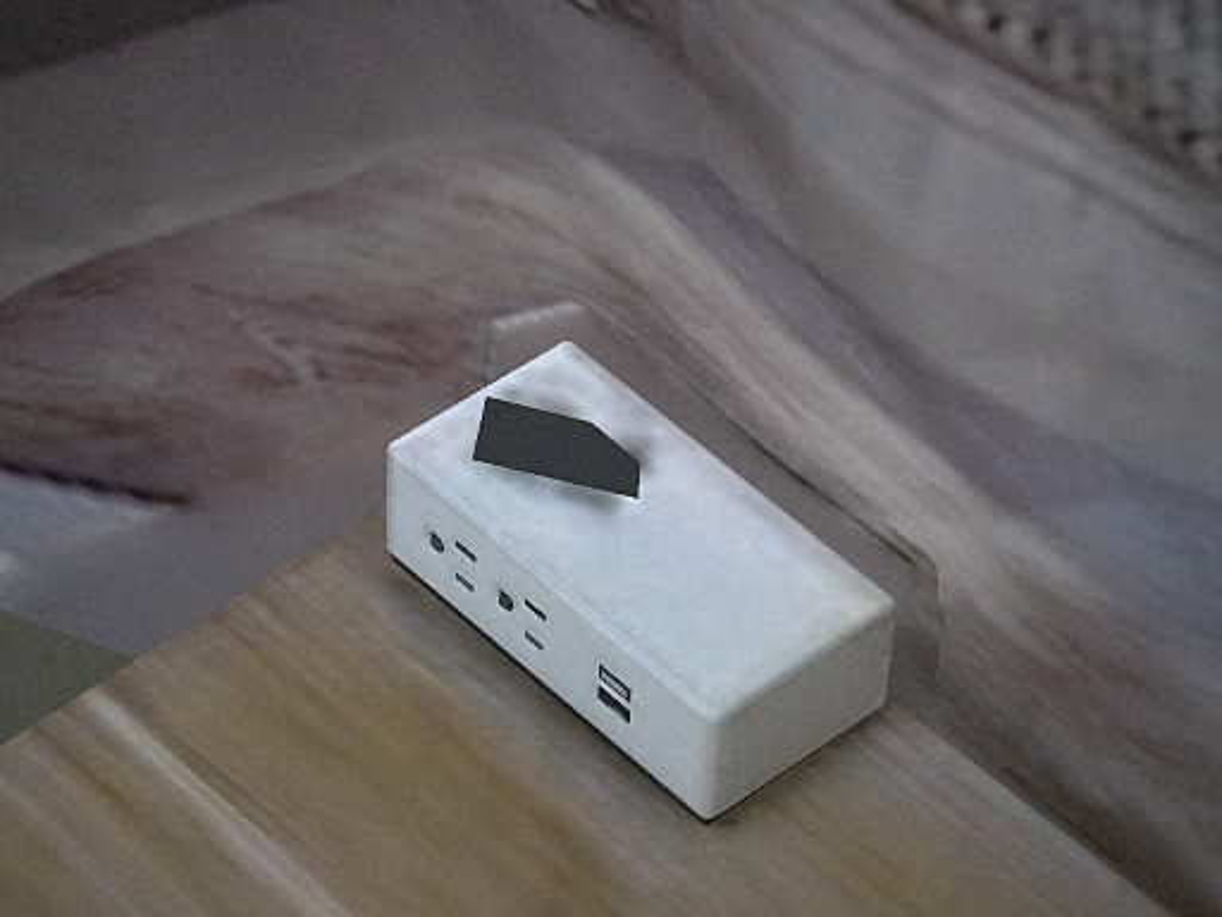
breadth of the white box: 0.3 feet.
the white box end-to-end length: 0.5 feet.
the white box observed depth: 4.5 feet.
